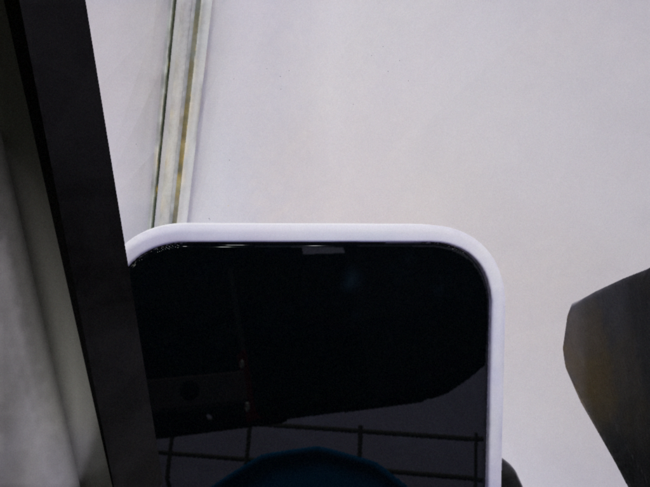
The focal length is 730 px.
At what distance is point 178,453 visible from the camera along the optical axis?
127 millimetres

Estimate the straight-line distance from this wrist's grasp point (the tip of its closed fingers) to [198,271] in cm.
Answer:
2.2

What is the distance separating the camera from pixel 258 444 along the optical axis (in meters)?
0.130

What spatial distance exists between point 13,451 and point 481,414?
123mm

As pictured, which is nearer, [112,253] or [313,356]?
[112,253]

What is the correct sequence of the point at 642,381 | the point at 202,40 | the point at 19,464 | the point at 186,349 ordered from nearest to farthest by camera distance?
the point at 19,464 → the point at 642,381 → the point at 186,349 → the point at 202,40

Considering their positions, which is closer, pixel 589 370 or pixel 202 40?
pixel 589 370

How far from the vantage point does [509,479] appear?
5.59 inches

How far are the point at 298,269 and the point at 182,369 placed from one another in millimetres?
27

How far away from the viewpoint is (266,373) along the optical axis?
0.130 metres

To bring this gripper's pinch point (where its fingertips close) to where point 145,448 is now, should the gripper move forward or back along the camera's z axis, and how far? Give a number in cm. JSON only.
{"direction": "back", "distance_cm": 9.0}

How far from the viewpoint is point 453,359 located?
13.7cm

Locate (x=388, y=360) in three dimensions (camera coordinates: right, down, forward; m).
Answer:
(0.012, 0.022, 0.134)

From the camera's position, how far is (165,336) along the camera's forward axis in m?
0.126

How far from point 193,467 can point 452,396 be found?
1.94 inches

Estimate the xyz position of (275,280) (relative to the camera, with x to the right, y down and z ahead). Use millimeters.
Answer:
(-9, 7, 129)

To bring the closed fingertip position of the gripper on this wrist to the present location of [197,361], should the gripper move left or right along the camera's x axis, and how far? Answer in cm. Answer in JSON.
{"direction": "left", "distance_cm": 2.2}

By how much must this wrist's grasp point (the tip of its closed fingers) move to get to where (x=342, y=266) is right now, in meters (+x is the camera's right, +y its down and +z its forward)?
(0.004, -0.004, 0.008)

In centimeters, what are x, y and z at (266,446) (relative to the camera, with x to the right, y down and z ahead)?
(-1.0, 3.7, 13.1)

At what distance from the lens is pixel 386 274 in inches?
5.25

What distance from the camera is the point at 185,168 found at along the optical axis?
0.674 m

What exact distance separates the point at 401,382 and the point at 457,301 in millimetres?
19

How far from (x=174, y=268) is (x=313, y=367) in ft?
0.101

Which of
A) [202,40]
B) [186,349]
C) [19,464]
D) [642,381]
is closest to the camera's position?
[19,464]

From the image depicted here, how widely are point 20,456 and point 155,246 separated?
0.328ft

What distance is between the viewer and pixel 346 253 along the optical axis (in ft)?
0.432

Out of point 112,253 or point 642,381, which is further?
point 642,381
